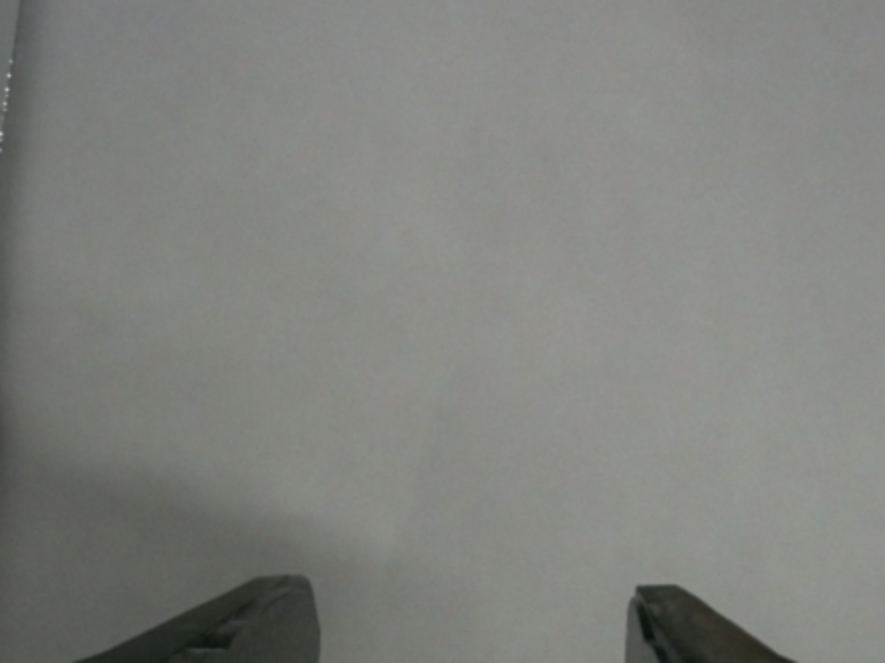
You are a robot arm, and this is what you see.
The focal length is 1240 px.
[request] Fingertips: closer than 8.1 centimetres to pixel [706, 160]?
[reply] Nope.
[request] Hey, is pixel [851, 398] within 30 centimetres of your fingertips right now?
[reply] Yep.
